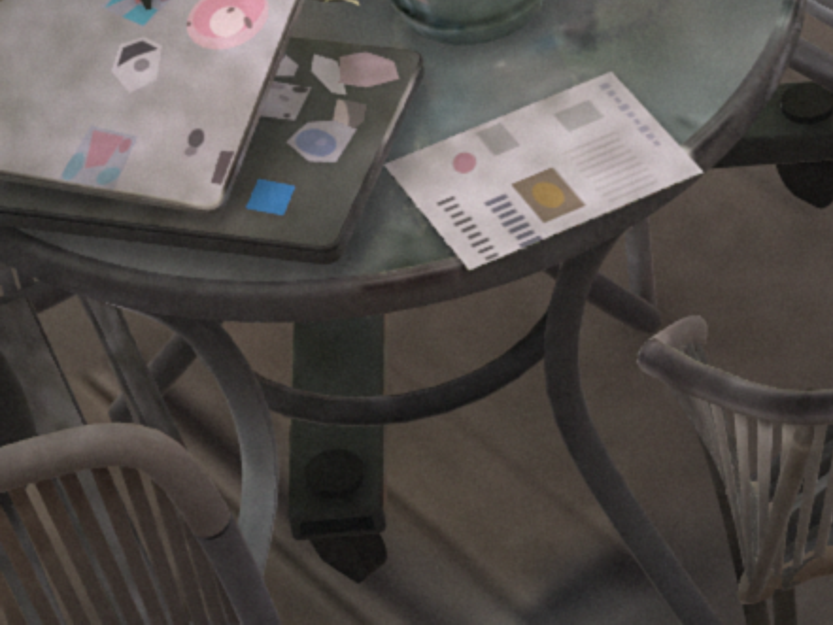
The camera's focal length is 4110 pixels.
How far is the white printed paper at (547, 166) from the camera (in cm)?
337.3
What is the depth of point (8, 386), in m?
3.396
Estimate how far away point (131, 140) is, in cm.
320.3
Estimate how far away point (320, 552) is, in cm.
391.2
